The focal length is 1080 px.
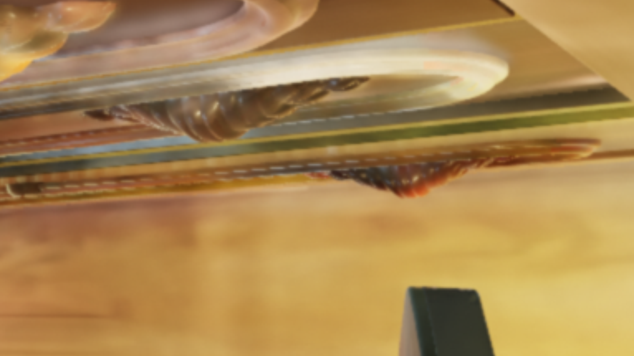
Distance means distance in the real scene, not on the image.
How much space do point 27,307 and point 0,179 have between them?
47.9cm

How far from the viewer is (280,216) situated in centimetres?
103.8

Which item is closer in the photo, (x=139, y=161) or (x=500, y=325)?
(x=139, y=161)

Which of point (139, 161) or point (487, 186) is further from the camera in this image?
point (487, 186)

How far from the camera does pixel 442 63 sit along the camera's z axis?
1.358 feet

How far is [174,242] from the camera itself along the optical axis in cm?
108.6

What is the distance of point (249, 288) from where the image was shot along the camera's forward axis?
104.7 centimetres

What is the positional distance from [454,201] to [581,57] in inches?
23.84

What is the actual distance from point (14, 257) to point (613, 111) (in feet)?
2.625

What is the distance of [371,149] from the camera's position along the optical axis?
0.638m

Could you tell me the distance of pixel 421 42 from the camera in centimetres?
39.4

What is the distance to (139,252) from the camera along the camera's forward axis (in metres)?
1.102

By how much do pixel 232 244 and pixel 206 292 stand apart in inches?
2.21

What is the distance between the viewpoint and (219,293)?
1.060 m

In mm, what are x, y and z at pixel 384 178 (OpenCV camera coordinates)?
(43, 0, 688)

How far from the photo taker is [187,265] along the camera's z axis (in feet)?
3.535

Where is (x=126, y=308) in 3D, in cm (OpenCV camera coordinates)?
(-19.7, 13.5, 110.4)

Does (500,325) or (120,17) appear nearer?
(120,17)

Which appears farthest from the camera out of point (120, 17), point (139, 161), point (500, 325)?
point (500, 325)

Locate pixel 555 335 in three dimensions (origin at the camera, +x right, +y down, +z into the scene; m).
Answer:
(0.201, 0.133, 0.924)

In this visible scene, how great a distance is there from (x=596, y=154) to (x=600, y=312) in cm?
19.7

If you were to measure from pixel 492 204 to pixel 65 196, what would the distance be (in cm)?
36.8

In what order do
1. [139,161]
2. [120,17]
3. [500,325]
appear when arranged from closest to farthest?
[120,17] < [139,161] < [500,325]
